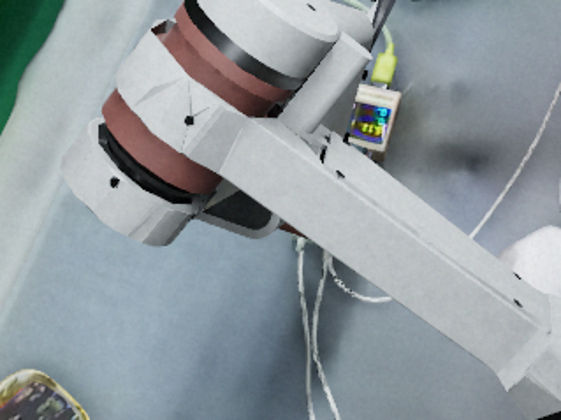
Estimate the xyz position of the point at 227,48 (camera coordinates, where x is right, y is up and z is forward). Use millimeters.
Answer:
(-16, 50, 629)

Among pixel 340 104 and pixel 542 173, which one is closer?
pixel 340 104

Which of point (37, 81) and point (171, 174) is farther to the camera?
point (37, 81)

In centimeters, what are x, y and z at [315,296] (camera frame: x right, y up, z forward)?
(1.8, -4.5, 106.9)

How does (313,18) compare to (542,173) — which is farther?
(542,173)

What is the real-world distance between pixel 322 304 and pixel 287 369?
0.041m

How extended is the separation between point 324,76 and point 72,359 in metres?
0.441

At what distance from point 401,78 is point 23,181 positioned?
0.215 meters

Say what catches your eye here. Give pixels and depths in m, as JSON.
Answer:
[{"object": "white usb cable", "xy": [378, 78], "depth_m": 1.119}]

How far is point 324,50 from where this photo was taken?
2.099 feet

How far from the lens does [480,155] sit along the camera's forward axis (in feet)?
3.626

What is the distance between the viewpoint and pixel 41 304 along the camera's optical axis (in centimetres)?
107.0

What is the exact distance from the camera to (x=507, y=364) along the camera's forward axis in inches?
26.26

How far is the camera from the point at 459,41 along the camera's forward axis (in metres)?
1.139

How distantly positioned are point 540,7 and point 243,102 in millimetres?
538

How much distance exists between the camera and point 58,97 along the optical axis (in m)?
1.127

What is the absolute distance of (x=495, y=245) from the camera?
1.080m

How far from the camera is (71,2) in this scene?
1.156 m
